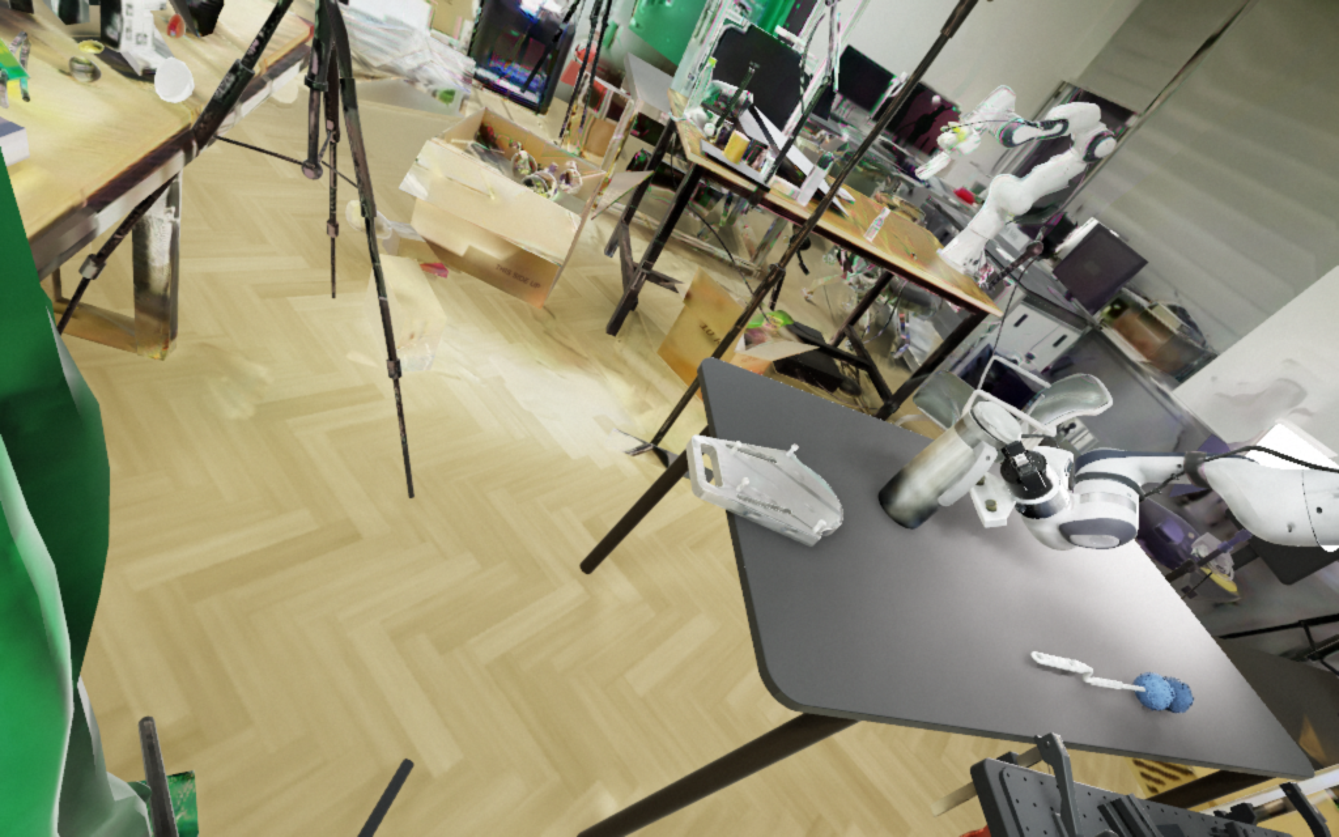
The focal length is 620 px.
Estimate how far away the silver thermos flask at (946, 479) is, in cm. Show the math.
Actual size ≈ 10.4 cm
Edges: (922, 451), (962, 496)
Size in pixels = √((962 − 922)² + (496 − 451)²) = 60 px
Depth = focal length × actual size ÷ size in pixels = 620 × 10.4 ÷ 60 = 107.5 cm
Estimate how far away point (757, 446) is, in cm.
104.8
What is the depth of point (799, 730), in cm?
83.2
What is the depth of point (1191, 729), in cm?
110.1
